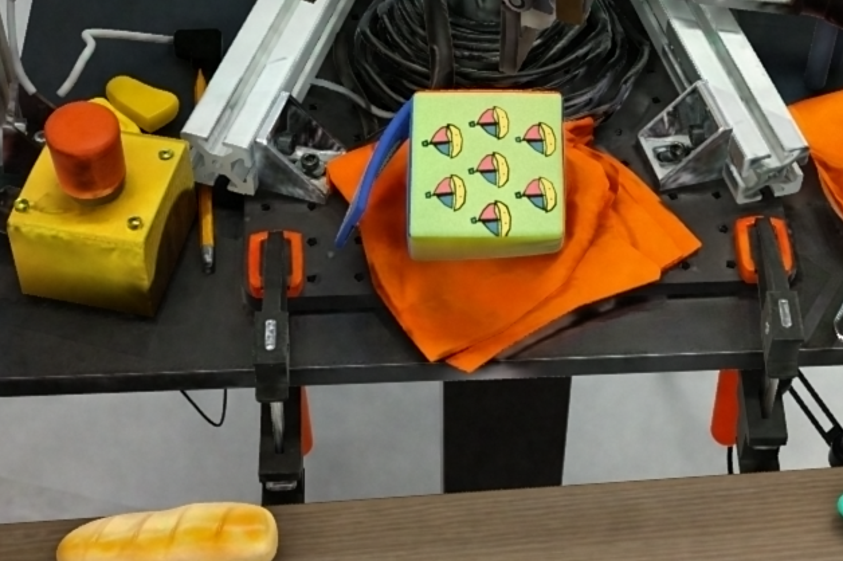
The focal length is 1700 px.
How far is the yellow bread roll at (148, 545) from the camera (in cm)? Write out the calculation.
True span ≈ 10.0 cm
Opposite edges: (56, 559), (276, 528)
Span in the image = √((276 - 56)² + (559 - 528)²) = 222 px
Depth = focal length × true span / span in the image = 1700 × 10.0 / 222 = 76.6 cm
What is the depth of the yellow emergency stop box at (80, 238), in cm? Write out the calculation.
True span ≈ 9.6 cm
Opposite edges: (56, 298), (126, 130)
Span in the image = √((126 - 56)² + (298 - 130)²) = 182 px
Depth = focal length × true span / span in the image = 1700 × 9.6 / 182 = 89.7 cm
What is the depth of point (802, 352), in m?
0.915
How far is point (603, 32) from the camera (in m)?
1.006
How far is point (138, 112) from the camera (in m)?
0.971
